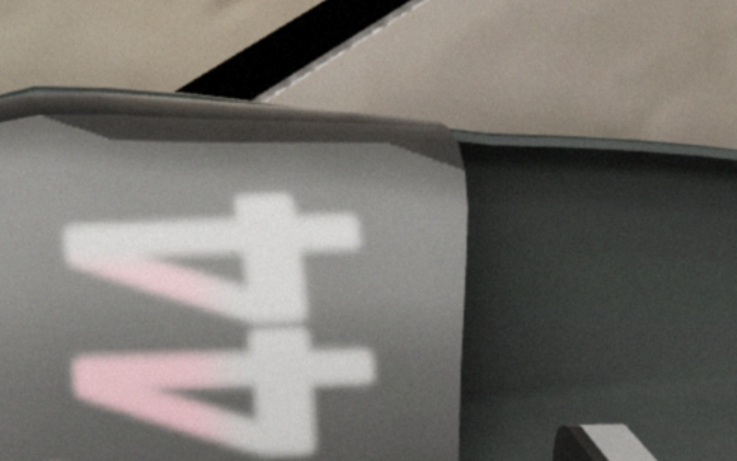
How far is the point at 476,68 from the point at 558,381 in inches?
2.19

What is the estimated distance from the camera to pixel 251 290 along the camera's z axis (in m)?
0.15

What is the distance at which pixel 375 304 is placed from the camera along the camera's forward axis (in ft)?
0.50

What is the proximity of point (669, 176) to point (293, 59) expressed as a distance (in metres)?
0.08

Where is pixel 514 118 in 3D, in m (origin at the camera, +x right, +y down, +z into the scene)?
(0.025, -0.019, 0.228)

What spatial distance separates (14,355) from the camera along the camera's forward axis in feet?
0.50

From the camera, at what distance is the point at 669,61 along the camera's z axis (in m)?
0.24

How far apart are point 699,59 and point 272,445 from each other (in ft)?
0.40

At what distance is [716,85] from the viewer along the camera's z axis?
23.8 cm

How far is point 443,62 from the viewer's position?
0.733 ft

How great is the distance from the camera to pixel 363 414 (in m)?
0.15

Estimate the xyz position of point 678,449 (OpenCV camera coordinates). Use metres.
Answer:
(0.049, 0.035, 0.212)

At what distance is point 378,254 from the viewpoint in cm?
15.4

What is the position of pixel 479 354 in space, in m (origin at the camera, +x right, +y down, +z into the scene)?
(0.017, 0.019, 0.202)

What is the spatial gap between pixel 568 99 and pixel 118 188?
100 millimetres

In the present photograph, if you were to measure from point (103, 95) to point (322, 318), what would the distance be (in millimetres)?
47

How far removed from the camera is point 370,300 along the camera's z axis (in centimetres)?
15.3

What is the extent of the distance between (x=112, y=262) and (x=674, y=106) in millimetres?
121
